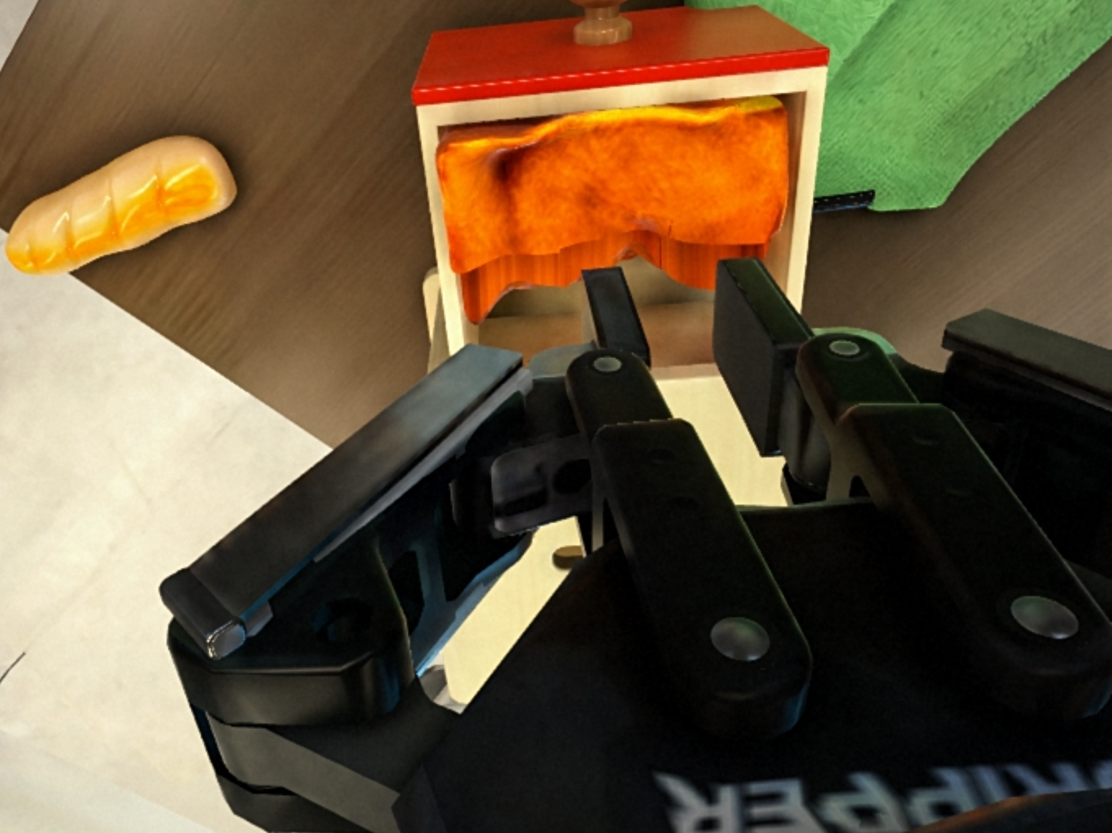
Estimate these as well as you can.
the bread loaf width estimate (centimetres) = 3.2
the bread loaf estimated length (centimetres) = 9.8
